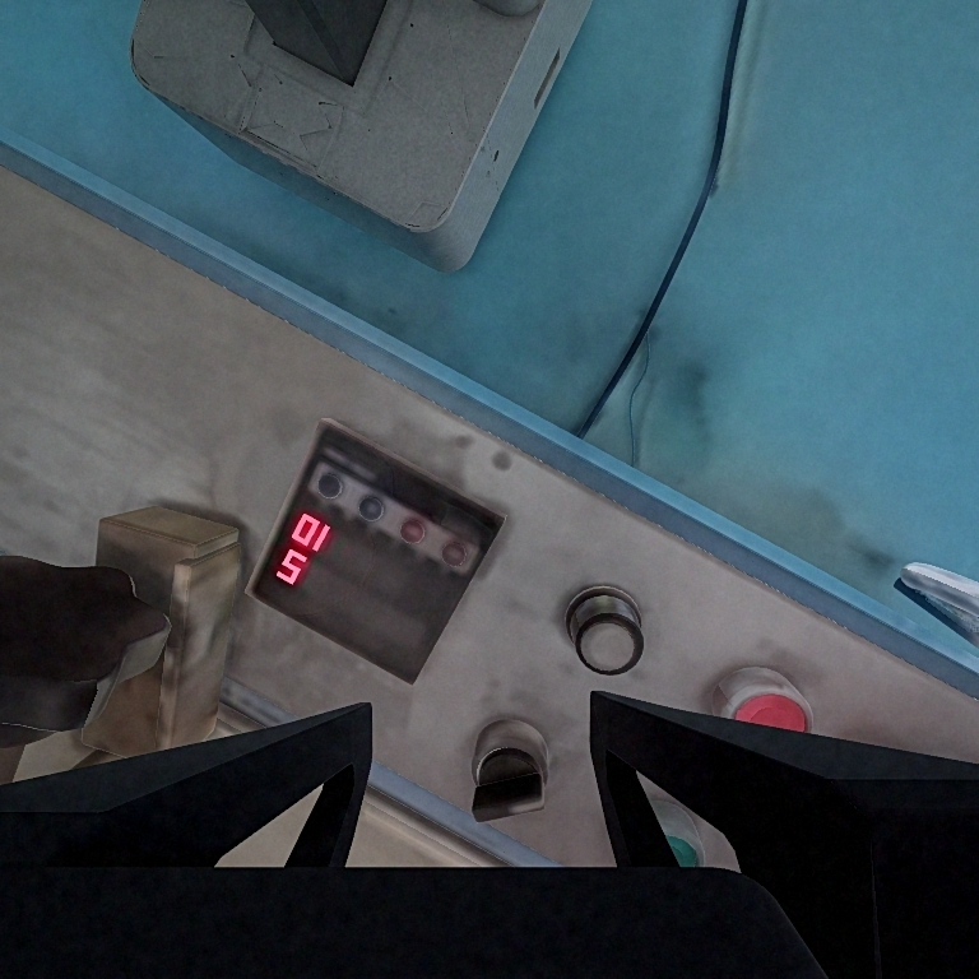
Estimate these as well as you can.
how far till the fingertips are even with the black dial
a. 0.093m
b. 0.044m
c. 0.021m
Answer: b
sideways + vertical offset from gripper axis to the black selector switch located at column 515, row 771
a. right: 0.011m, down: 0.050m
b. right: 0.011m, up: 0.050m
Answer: a
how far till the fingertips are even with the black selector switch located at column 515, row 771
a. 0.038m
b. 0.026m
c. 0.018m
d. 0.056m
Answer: d
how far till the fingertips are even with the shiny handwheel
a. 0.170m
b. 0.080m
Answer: a
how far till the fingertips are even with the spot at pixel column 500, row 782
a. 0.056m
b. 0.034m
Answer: a
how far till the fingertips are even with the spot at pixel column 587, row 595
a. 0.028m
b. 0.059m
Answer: b
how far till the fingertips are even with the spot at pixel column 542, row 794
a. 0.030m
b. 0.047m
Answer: b
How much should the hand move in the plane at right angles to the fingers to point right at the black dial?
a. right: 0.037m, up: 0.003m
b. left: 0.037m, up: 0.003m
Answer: a
